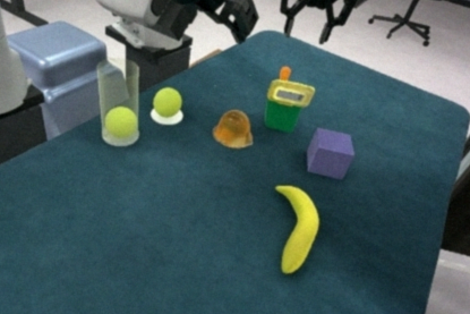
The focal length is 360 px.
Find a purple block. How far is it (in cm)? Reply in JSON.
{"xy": [332, 162], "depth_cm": 72.7}
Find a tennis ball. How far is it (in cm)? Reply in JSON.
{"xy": [172, 100], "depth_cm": 78.2}
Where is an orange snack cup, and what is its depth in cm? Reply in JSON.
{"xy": [233, 126], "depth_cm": 76.2}
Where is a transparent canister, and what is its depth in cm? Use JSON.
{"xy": [121, 81], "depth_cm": 62.3}
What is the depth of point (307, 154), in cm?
79.3
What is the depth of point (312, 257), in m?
0.591
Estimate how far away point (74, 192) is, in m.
0.624
